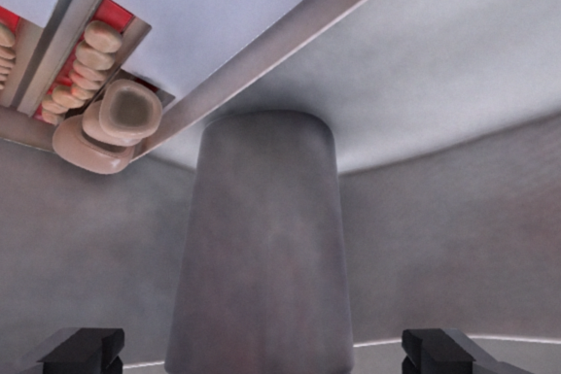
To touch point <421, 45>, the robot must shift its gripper 5.1 centimetres right, 9.3 centimetres up and 0.6 centimetres forward.
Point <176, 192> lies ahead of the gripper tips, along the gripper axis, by 9.0 centimetres.
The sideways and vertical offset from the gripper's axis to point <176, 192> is 5.5 centimetres left and 4.0 centimetres up.
